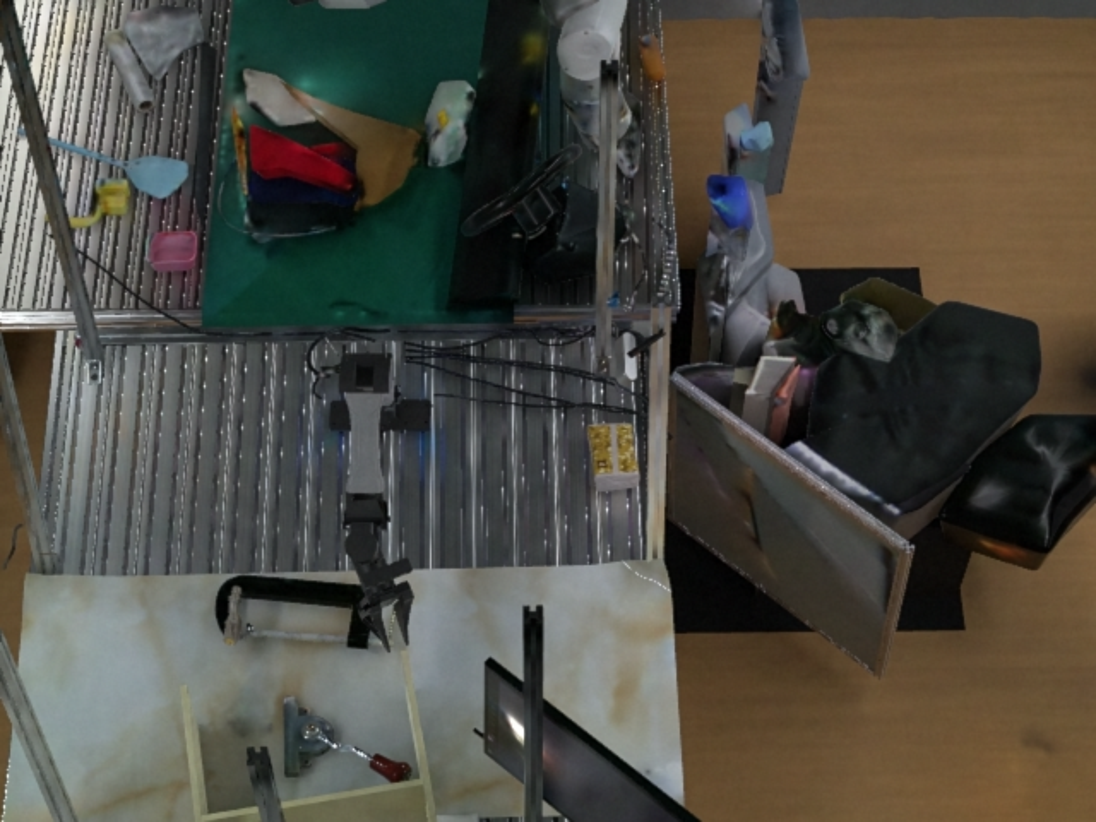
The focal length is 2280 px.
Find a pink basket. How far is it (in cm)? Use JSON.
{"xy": [161, 252], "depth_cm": 474.1}
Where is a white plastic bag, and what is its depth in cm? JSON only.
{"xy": [456, 125], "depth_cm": 489.0}
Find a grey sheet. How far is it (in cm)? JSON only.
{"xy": [165, 33], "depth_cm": 504.7}
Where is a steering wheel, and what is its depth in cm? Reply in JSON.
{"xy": [552, 225], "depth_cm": 462.2}
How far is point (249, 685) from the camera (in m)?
4.158
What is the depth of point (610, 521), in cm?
436.5
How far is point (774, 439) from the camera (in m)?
4.897
